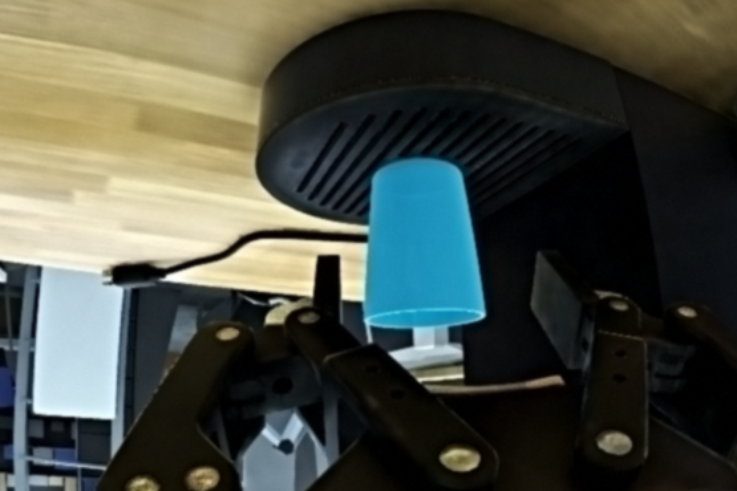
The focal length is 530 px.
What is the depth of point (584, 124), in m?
0.152
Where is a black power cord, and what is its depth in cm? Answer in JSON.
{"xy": [130, 272], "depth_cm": 41.4}
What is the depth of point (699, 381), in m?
0.114
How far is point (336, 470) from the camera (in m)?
0.082
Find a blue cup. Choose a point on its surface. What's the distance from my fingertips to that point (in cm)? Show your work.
Where the fingertips would meet: at (438, 274), depth ≈ 17.3 cm
Blue cup: at (407, 264), depth ≈ 16.5 cm
Ahead = object depth − fingertip depth = 16.5 − 17.3 = -0.8 cm
Right of the fingertips ≈ -1.1 cm
Down from the fingertips ≈ -0.3 cm
Total distance = √(ahead² + right² + down²) = √((-0.8)² + (-1.1)² + (-0.3)²) = 1.4 cm
